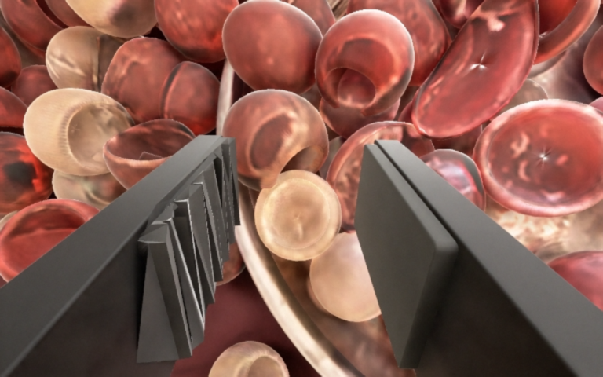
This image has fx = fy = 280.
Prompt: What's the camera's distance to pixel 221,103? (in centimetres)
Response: It's roughly 11.2 cm from the lens.

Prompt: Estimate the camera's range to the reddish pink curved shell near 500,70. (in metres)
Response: About 0.099 m.

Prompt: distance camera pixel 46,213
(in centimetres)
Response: Estimated at 9.7 cm.

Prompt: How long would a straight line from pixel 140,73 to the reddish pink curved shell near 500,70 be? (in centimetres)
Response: Roughly 13.1 cm.

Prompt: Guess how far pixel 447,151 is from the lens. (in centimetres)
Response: That's 9.6 cm.

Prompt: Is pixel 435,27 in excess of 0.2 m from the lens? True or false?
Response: false

